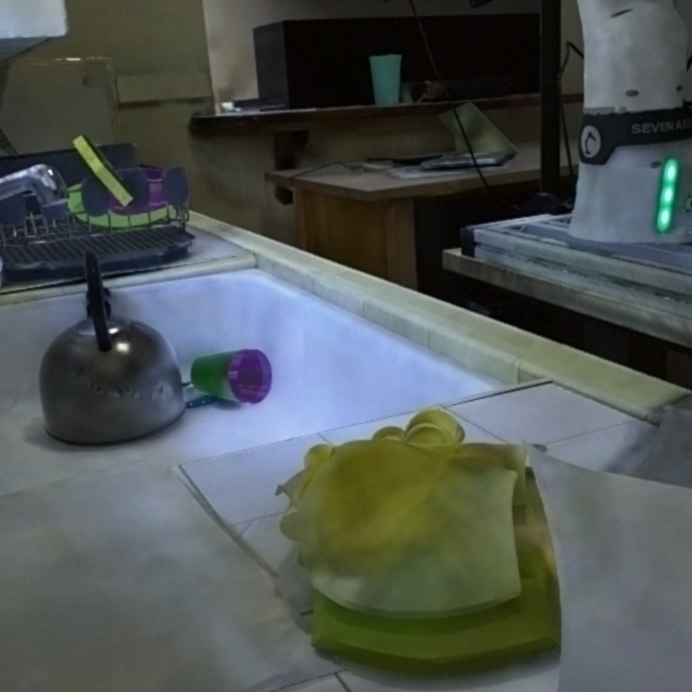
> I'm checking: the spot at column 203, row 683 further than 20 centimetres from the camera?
yes
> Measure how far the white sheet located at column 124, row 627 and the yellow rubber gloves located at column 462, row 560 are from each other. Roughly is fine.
17 centimetres
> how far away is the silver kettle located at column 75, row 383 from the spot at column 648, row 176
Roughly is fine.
73 centimetres
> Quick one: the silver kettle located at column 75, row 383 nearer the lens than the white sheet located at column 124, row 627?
no
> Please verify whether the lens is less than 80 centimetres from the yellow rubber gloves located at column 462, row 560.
yes
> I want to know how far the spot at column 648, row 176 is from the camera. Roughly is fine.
98 centimetres
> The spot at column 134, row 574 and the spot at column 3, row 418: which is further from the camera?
the spot at column 3, row 418
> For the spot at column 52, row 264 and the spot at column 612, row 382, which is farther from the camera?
the spot at column 52, row 264
